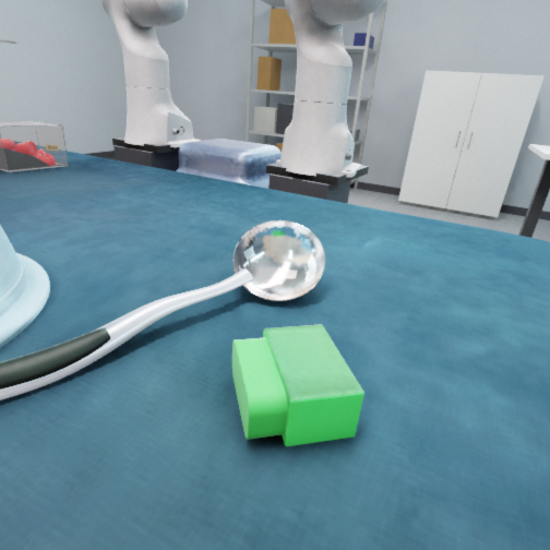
Input: Determine the distance from the surface at (331, 275) to the green block located at (313, 379).
Output: approx. 19.7 cm
Input: What depth does the camera see the green block located at (313, 379) at?
Output: approx. 18.9 cm
Input: Which is at less depth: the clear box located at (28, 151) or the surface at (331, 275)?
Output: the surface at (331, 275)
Input: Kindly provide the distance between the clear box located at (28, 151) and the surface at (319, 329).
Output: approx. 70.1 cm
Input: how far is it the surface at (531, 447) to the surface at (399, 443)
Output: approx. 7.0 cm
Input: Give the range difference of the surface at (319, 329) relative to the surface at (319, 422).
Output: approx. 4.6 cm
